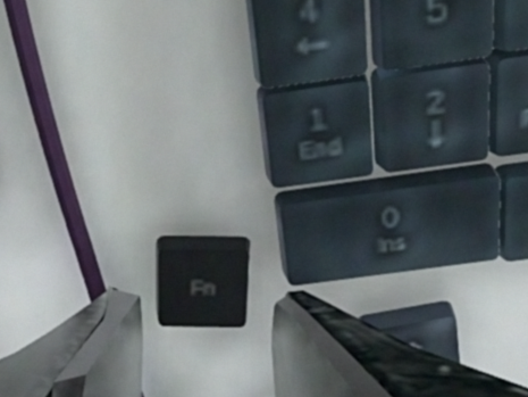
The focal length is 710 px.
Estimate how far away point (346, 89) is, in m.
0.104
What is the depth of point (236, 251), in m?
0.114
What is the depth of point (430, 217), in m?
0.111
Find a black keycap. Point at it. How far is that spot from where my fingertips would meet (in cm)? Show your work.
Where the fingertips would meet: pixel (203, 284), depth ~ 10.4 cm
Black keycap: pixel (207, 275), depth ~ 11.5 cm
Ahead = object depth - fingertip depth = 11.5 - 10.4 = 1.1 cm
Right of the fingertips ~ 0.1 cm
Down from the fingertips ~ 0.0 cm
Distance = sqrt(ahead**2 + right**2 + down**2) = sqrt(1.1**2 + 0.1**2 + 0.0**2) = 1.1 cm
